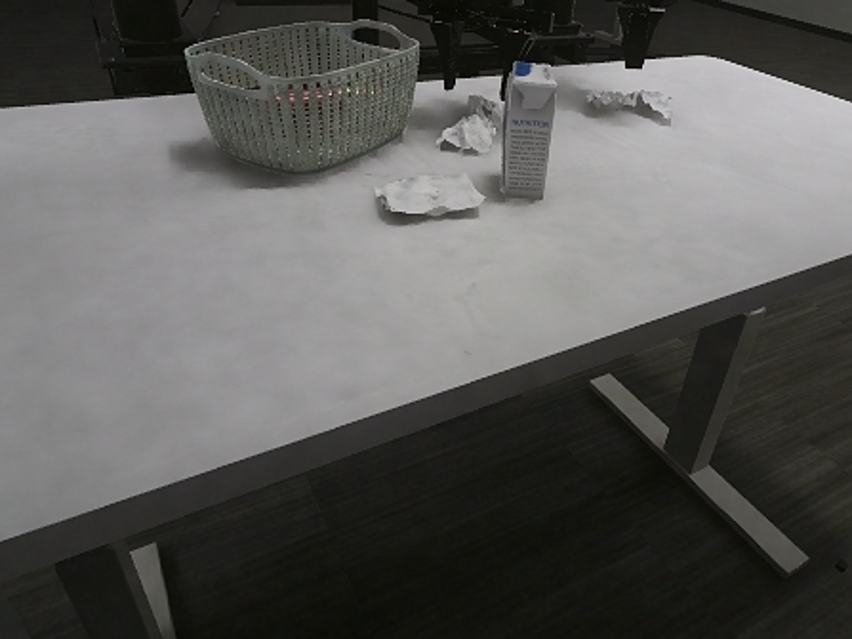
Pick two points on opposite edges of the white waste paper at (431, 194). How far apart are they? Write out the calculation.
Physical span ≈ 8.6 cm
Edge pixels: (383, 204), (474, 187)
Span in the image = sqrt((474 - 383)^2 + (204 - 187)^2) = 93 px
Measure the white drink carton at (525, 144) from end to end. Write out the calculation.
Physical span ≈ 12.0 cm
Edge pixels: (521, 197), (533, 62)
Span in the image = sqrt((533 - 521)^2 + (197 - 62)^2) = 136 px
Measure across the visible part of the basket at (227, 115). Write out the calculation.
Physical span ≈ 20.5 cm
Edge pixels: (203, 114), (415, 82)
Span in the image = sqrt((415 - 203)^2 + (114 - 82)^2) = 214 px
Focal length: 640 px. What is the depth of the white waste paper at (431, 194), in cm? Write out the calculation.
Distance from the camera = focal length * physical span / span in the image = 640 * 8.6 / 93 = 59.2 cm
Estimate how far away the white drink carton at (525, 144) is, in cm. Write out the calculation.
Distance from the camera = focal length * physical span / span in the image = 640 * 12.0 / 136 = 56.5 cm
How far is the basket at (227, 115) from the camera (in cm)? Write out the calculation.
Distance from the camera = focal length * physical span / span in the image = 640 * 20.5 / 214 = 61.3 cm
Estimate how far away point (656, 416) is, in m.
1.452
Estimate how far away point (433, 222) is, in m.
0.543
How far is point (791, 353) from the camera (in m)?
1.695
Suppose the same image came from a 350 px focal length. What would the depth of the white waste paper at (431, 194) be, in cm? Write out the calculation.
Distance from the camera = focal length * physical span / span in the image = 350 * 8.6 / 93 = 32.4 cm
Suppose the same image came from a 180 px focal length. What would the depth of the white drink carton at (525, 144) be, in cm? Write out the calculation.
Distance from the camera = focal length * physical span / span in the image = 180 * 12.0 / 136 = 15.9 cm
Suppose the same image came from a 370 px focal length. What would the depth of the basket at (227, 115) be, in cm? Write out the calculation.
Distance from the camera = focal length * physical span / span in the image = 370 * 20.5 / 214 = 35.4 cm
